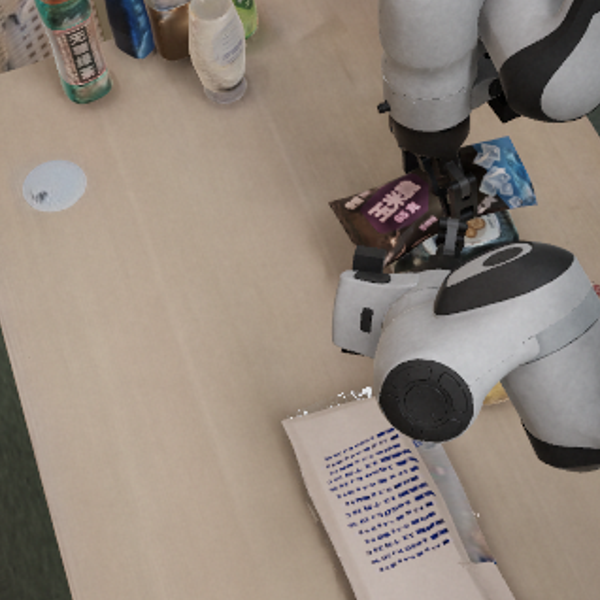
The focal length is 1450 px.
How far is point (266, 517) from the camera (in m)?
1.414
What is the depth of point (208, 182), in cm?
166.3
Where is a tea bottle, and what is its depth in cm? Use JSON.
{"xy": [76, 12], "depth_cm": 163.0}
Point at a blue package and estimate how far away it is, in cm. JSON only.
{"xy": [123, 29], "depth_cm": 174.8}
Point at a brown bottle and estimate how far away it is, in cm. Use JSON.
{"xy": [172, 17], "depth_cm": 171.2}
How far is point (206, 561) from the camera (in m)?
1.396
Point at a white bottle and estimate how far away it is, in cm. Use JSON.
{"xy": [216, 46], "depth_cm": 163.9}
